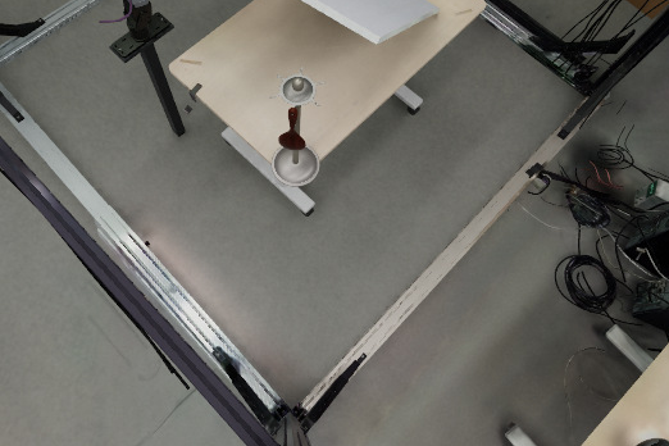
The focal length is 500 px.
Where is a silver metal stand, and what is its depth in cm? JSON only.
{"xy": [283, 165], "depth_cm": 153.0}
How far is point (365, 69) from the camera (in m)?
1.686
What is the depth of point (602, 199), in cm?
218.8
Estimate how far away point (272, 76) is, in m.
1.668
